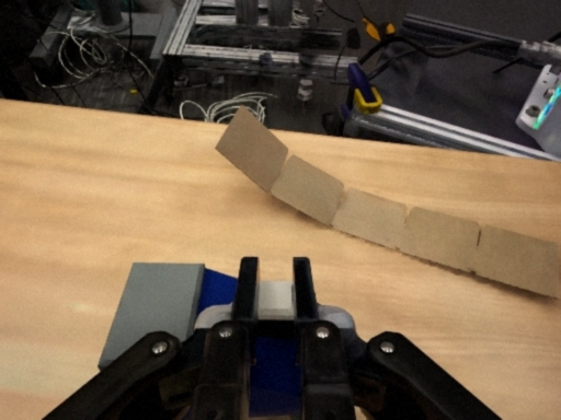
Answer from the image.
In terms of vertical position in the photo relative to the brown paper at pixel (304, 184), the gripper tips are further down.
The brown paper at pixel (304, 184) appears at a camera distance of 300 millimeters.
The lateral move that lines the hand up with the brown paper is 19 millimeters to the right.
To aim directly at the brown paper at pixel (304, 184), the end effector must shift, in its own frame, down.
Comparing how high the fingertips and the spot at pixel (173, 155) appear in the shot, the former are lower.
